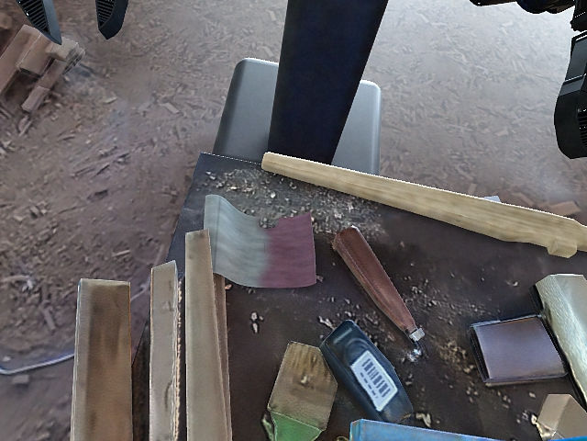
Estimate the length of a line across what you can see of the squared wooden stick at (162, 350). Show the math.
Actual size ≈ 2.6 cm
Edges: (150, 350), (176, 350)
Apparent size = 176 - 150 = 26 px
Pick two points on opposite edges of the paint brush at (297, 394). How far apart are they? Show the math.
Actual size ≈ 6.0 cm
Edges: (273, 387), (331, 404)
Apparent size = √((331 - 273)² + (404 - 387)²) = 60 px
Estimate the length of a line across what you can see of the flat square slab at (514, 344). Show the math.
Actual size ≈ 6.6 cm
Edges: (512, 319), (519, 380)
Apparent size = √((519 - 512)² + (380 - 319)²) = 61 px
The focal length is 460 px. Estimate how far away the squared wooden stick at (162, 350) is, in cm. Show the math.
Distance = focal length × actual size / apparent size = 460 × 2.6 / 26 = 46.0 cm
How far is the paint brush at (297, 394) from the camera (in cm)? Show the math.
Distance = focal length × actual size / apparent size = 460 × 6.0 / 60 = 46.0 cm
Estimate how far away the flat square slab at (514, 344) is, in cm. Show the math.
Distance = focal length × actual size / apparent size = 460 × 6.6 / 61 = 49.8 cm
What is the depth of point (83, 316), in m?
0.43
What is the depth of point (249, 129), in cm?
127.0
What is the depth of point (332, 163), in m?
1.25
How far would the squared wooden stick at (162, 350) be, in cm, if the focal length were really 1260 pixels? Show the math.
Distance = focal length × actual size / apparent size = 1260 × 2.6 / 26 = 126.0 cm
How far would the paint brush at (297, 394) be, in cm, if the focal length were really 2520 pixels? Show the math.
Distance = focal length × actual size / apparent size = 2520 × 6.0 / 60 = 252.0 cm
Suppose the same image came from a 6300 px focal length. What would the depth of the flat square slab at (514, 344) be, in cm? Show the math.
Distance = focal length × actual size / apparent size = 6300 × 6.6 / 61 = 681.6 cm
